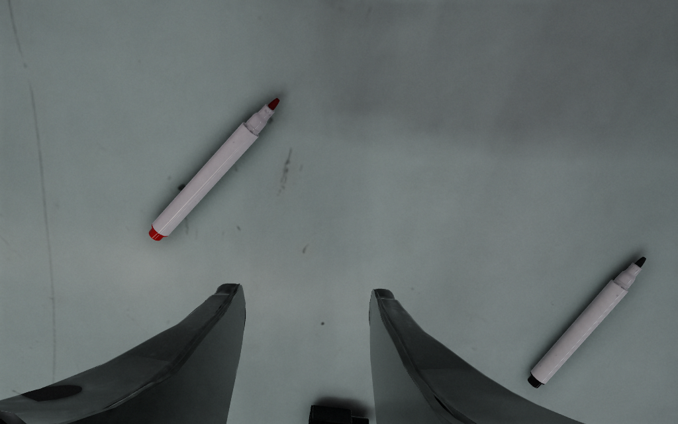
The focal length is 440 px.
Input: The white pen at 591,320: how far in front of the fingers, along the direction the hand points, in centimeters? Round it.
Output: 4 centimeters
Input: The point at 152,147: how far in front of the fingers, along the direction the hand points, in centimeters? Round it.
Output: 8 centimeters
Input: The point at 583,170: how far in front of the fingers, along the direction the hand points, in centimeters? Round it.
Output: 8 centimeters
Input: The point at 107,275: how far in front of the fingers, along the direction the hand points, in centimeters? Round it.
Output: 5 centimeters
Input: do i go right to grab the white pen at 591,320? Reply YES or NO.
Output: YES
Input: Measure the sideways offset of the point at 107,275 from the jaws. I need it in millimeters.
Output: 109 millimeters left
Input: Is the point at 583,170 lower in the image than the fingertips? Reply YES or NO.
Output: NO
